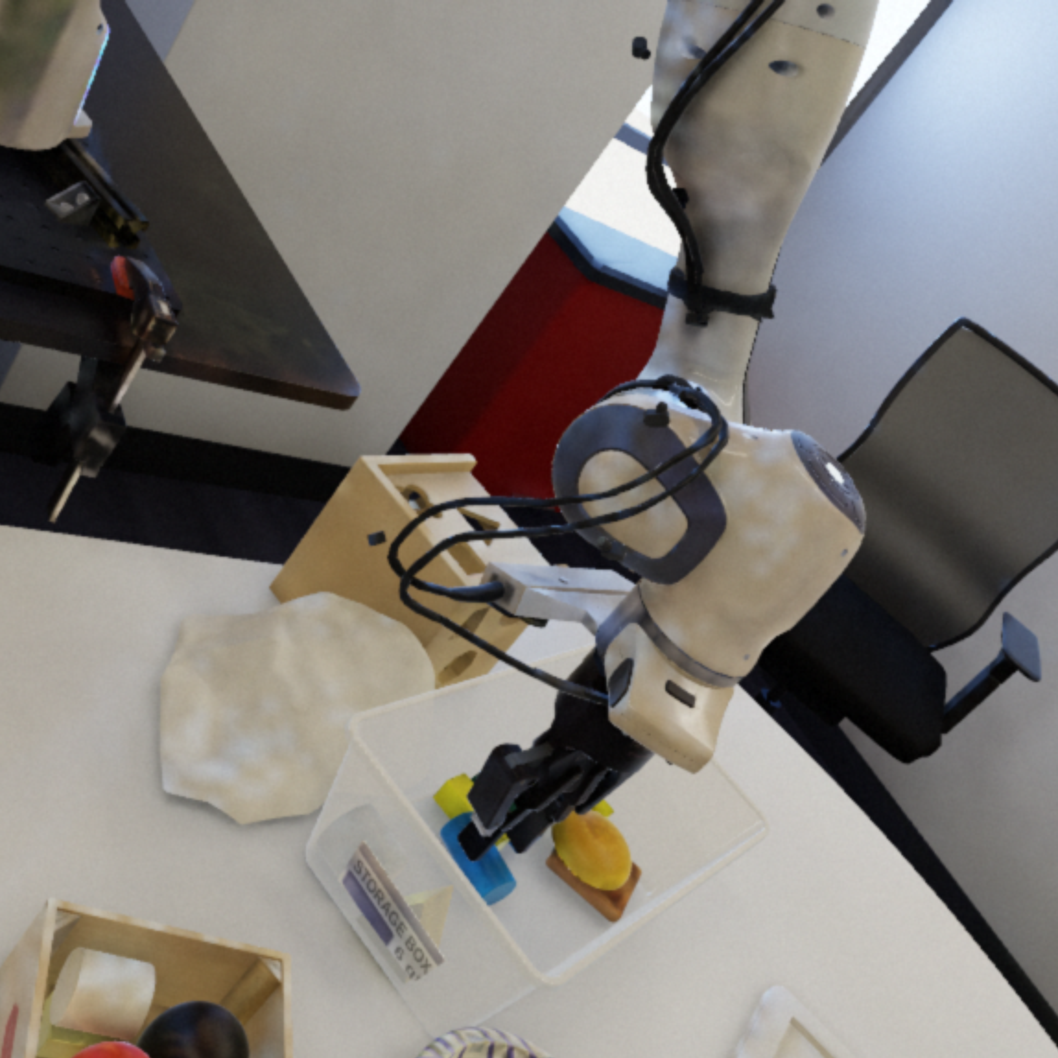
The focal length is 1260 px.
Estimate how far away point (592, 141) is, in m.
2.278
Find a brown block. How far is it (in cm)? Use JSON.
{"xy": [605, 904], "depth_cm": 94.0}
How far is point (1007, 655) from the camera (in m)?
2.288
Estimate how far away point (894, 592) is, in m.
2.680
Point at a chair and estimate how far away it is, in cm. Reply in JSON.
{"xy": [953, 517], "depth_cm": 259.3}
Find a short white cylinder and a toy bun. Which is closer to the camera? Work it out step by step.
Short white cylinder: at (80, 999), depth ≈ 59.2 cm
Toy bun: at (583, 845), depth ≈ 94.0 cm
Compare the depths: 59.2 < 94.0
Closer: short white cylinder
